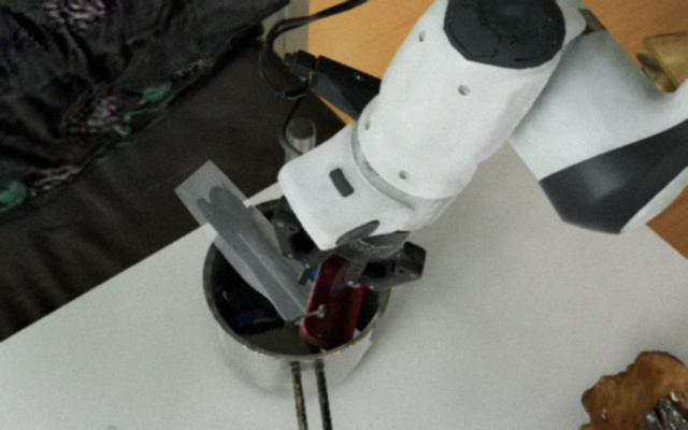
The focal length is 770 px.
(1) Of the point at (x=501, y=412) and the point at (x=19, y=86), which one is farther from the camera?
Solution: The point at (x=19, y=86).
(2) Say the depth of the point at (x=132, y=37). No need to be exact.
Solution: 44 inches.
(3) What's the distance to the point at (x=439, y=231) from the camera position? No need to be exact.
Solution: 34 inches.
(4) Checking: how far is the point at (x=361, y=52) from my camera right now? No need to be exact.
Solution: 82 inches.
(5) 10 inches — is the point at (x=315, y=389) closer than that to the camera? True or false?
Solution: False.
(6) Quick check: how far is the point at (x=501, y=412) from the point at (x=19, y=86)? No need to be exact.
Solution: 30 inches.
